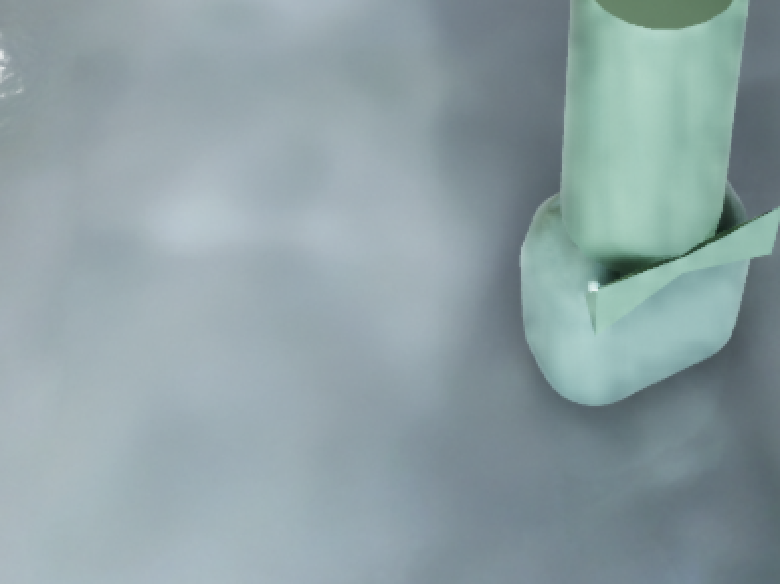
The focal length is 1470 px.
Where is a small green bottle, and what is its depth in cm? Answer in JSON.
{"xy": [604, 333], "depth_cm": 19.2}
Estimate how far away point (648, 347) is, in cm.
20.1
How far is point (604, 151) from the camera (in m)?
0.166
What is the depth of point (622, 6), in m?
0.149
